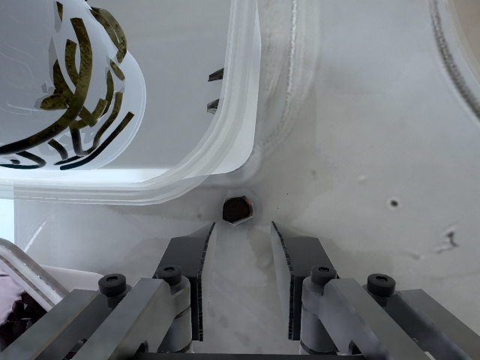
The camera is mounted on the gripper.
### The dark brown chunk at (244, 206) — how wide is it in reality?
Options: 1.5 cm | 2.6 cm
1.5 cm

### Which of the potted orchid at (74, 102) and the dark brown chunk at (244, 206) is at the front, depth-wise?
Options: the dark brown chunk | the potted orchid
the potted orchid

